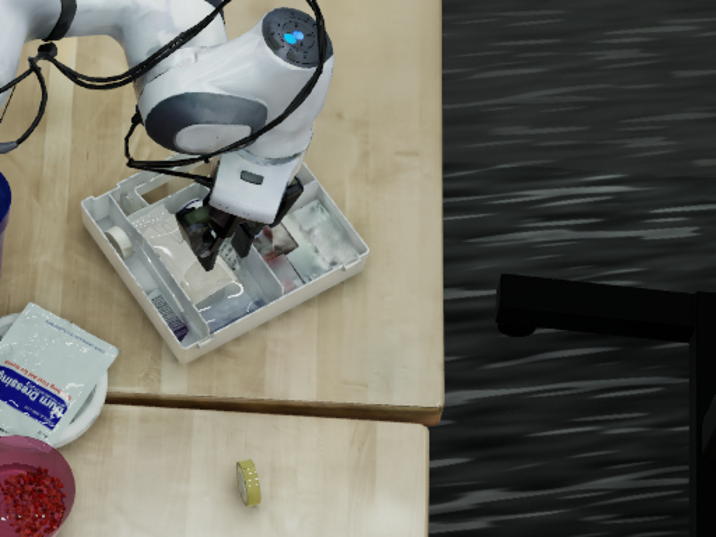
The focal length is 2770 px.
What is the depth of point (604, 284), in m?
3.875
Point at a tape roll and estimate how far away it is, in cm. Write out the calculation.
Position in the image: (246, 476)
Edges: (244, 460), (253, 505)
Size in the image = sqrt((253 - 244)^2 + (505 - 460)^2) = 46 px
Real size: about 4.5 cm
Depth = focal length * real size / size in the image = 2770 * 4.5 / 46 = 271.0 cm
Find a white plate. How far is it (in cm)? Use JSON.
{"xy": [91, 403], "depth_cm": 273.9}
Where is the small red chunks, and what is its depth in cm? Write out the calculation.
Position in the image: (52, 502)
Edges: (9, 507), (65, 496)
Size in the image = sqrt((65 - 9)^2 + (507 - 496)^2) = 57 px
Real size: about 5.5 cm
Depth = focal length * real size / size in the image = 2770 * 5.5 / 57 = 267.3 cm
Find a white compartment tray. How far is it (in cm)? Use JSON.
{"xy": [108, 204], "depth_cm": 286.5}
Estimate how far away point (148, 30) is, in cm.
252.6
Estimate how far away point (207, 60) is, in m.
2.496
